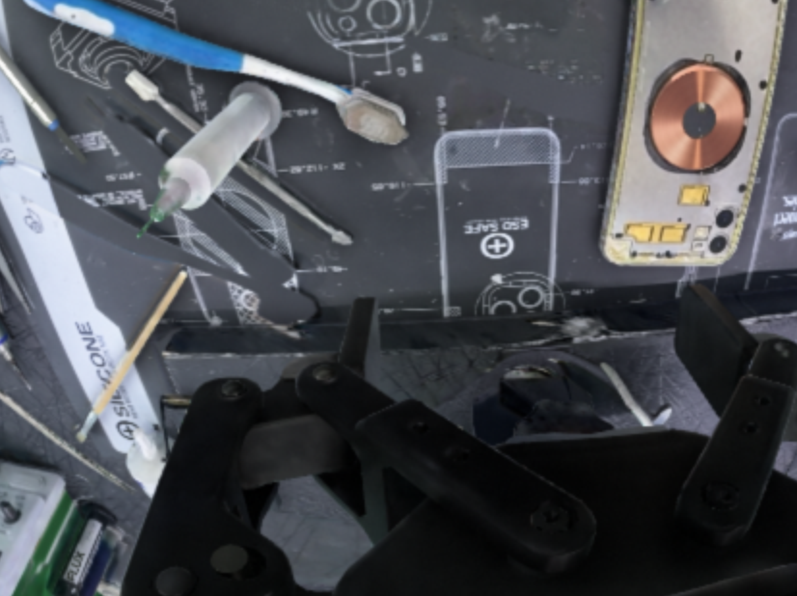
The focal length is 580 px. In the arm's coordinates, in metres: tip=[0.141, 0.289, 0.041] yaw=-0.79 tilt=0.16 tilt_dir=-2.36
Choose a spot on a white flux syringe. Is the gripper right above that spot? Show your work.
White flux syringe: at (219, 155)
Going straight down, the gripper lands at: (493, 171)
Error right in the picture ≈ -0.098 m
Error up in the picture ≈ 0.037 m
Picture right, in the arm's axes = (cos(yaw), sin(yaw)) = (cos(-0.79), sin(-0.79)) = (0.704, -0.710)
Picture up, in the arm's axes = (-sin(yaw), cos(yaw)) = (0.710, 0.704)
Move = error right * picture right + error up * picture up = -0.098 * (0.704, -0.710) + 0.037 * (0.710, 0.704) = (-0.043, 0.096) m
New position = tip + move = (0.141, 0.289) + (-0.043, 0.096) = (0.098, 0.385) m
Distance to move = sqrt((-0.043)^2 + 0.096^2) = 0.105 m
Lined up (within 0.02 m)? 0.105 >= 0.02, so no
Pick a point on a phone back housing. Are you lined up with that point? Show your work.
Phone back housing: at (691, 182)
Going straight down, the gripper lands at: (493, 171)
Error right in the picture ≈ 0.093 m
Error up in the picture ≈ -0.002 m
Picture right, in the arm's axes = (cos(yaw), sin(yaw)) = (cos(-0.79), sin(-0.79)) = (0.704, -0.710)
Picture up, in the arm's axes = (-sin(yaw), cos(yaw)) = (0.710, 0.704)
Move = error right * picture right + error up * picture up = 0.093 * (0.704, -0.710) + (-0.002) * (0.710, 0.704) = (0.064, -0.067) m
New position = tip + move = (0.141, 0.289) + (0.064, -0.067) = (0.205, 0.222) m
Distance to move = sqrt(0.064^2 + (-0.067)^2) = 0.093 m
Lined up (within 0.02 m)? 0.093 >= 0.02, so no
